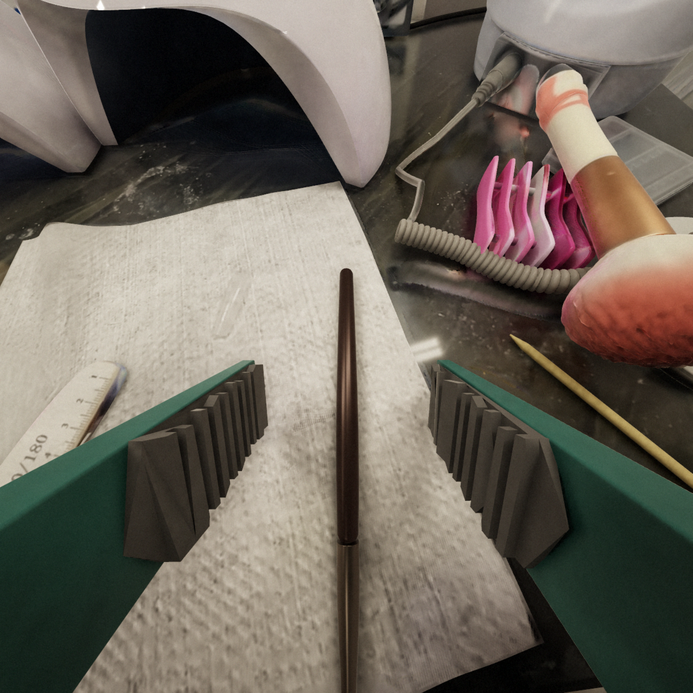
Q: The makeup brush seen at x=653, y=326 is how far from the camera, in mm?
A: 64 millimeters
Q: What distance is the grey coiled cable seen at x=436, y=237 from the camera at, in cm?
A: 11 centimeters
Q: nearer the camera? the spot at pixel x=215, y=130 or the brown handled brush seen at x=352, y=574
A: The brown handled brush seen at x=352, y=574
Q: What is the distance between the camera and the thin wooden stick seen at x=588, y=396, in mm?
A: 90 millimeters
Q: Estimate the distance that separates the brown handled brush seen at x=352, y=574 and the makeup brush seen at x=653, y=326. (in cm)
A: 11 centimeters
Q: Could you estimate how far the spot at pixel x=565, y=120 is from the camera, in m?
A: 0.12 meters
